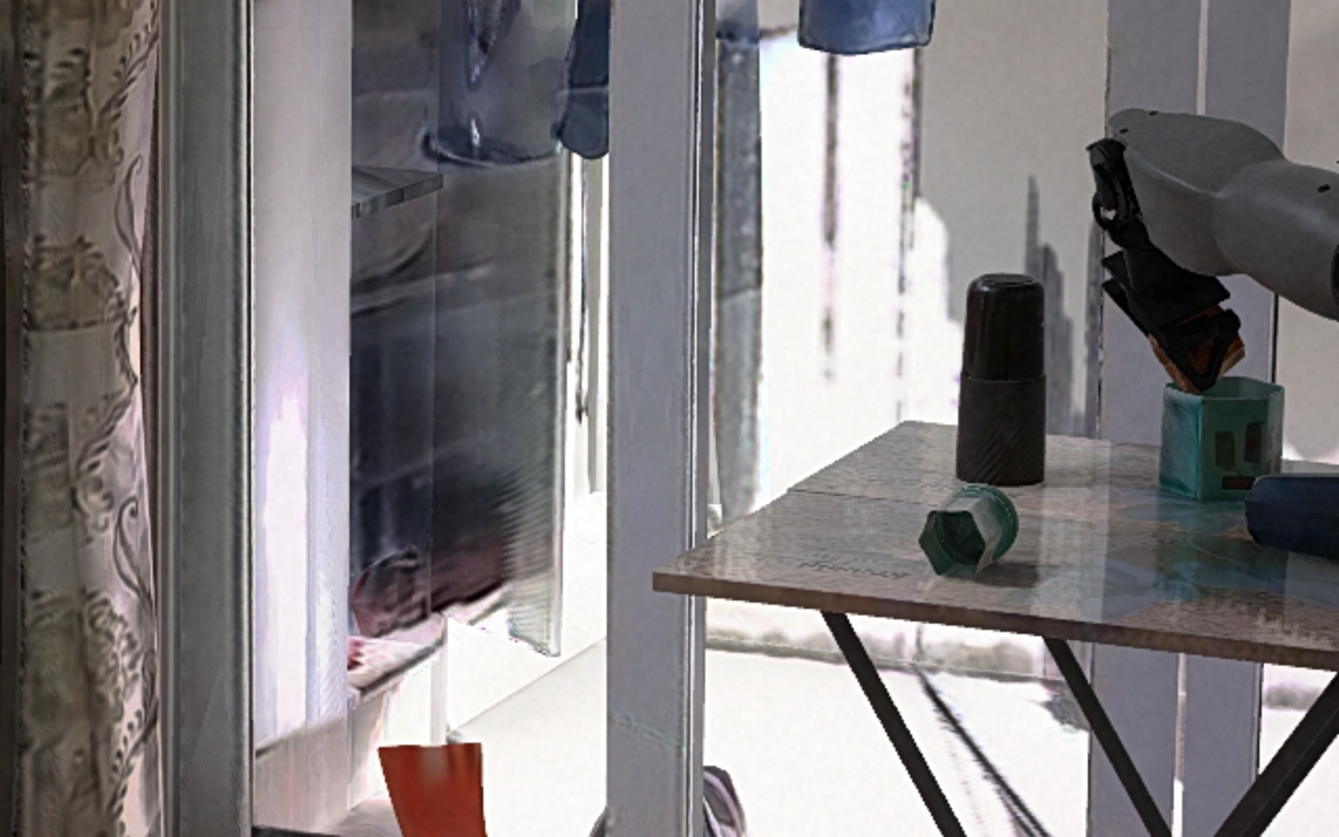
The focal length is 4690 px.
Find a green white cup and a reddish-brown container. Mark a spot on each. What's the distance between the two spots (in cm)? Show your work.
Green white cup: pixel (963, 549), depth: about 384.3 cm
Reddish-brown container: pixel (448, 806), depth: about 344.6 cm
Offset in the image plane: about 44.1 cm
Depth offset = 384.3 - 344.6 = 39.7 cm
Total distance = sqrt(offset in the image plane^2 + depth offset^2) = sqrt(44.1^2 + 39.7^2) = 59.3 cm
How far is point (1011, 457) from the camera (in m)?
4.11
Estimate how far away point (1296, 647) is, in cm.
358.9
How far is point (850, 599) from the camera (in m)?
3.71
